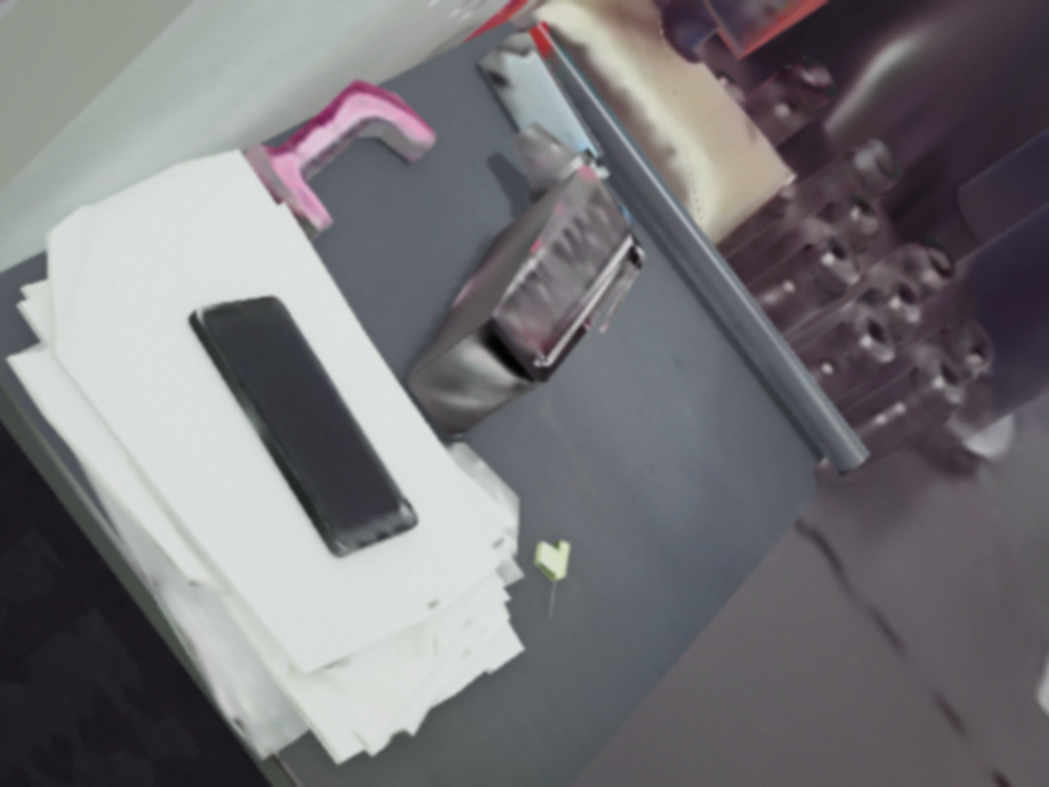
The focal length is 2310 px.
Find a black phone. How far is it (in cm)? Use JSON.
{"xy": [263, 370], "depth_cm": 139.8}
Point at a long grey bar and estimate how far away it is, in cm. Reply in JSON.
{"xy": [811, 401], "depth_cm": 185.4}
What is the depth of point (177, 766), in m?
1.340
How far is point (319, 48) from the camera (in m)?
1.419
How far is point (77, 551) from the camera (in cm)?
131.7
